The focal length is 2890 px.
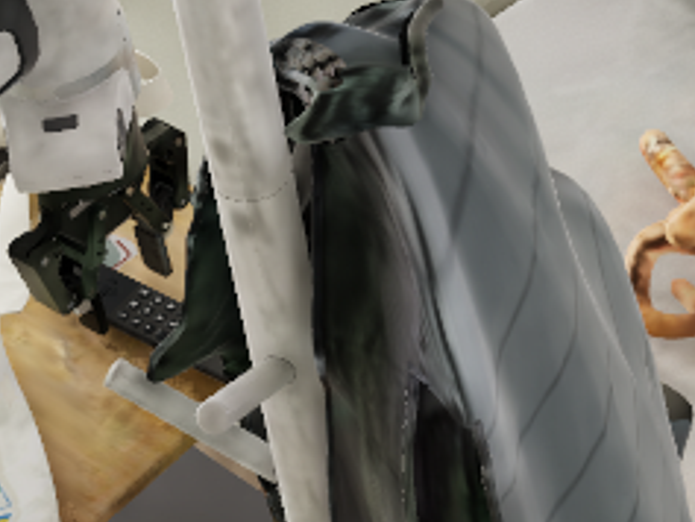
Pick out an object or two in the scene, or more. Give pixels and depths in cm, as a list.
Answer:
- garment (546, 435): 143.0 cm
- coat stand (244, 139): 134.7 cm

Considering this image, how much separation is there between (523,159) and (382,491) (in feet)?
0.58

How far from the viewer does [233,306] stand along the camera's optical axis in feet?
4.99

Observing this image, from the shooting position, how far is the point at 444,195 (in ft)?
4.46

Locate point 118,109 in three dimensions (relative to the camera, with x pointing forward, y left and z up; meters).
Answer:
(1.704, 0.133, 0.088)

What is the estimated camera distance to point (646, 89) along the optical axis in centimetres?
275.1

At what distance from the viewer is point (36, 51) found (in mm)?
1662

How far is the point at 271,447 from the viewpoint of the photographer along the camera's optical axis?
4.983 feet

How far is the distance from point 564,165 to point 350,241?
133.9cm

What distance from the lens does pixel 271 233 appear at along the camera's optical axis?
4.564 ft

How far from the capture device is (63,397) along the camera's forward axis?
1889 millimetres

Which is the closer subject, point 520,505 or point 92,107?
point 520,505

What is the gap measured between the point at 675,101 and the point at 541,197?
1.31m

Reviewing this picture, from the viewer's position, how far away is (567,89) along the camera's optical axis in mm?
2771

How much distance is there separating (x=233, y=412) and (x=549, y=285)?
0.568 feet

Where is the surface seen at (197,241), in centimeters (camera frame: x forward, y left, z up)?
(150.8, 7.7, 1.0)
